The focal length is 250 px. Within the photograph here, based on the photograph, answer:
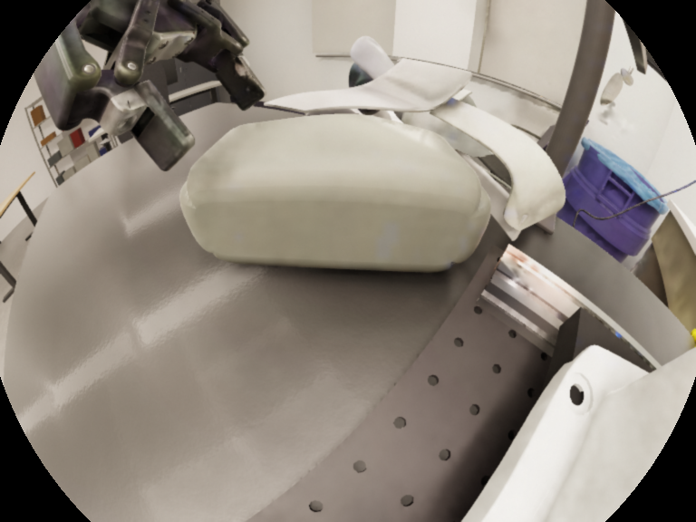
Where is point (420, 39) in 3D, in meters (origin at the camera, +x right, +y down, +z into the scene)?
(0.524, -1.592, 1.268)

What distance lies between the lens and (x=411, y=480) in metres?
0.07

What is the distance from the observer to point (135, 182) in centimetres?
26.0

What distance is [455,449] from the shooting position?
0.08 metres

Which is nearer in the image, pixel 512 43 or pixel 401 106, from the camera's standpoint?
pixel 401 106

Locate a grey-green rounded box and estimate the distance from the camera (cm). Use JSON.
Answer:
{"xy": [404, 183], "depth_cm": 10.6}

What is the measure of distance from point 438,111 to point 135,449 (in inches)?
10.30

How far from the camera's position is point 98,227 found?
19.5 cm

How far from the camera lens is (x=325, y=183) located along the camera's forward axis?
106 millimetres

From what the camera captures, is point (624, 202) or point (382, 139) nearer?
point (382, 139)

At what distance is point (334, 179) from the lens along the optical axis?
106mm

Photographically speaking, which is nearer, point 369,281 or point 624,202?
point 369,281

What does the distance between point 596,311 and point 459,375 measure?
0.338 ft

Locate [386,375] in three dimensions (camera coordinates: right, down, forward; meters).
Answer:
(0.019, 0.057, 0.116)

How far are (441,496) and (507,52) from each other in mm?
1848

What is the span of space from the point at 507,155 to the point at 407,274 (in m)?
0.10

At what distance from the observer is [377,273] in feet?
0.53

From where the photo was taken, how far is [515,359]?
0.10 metres
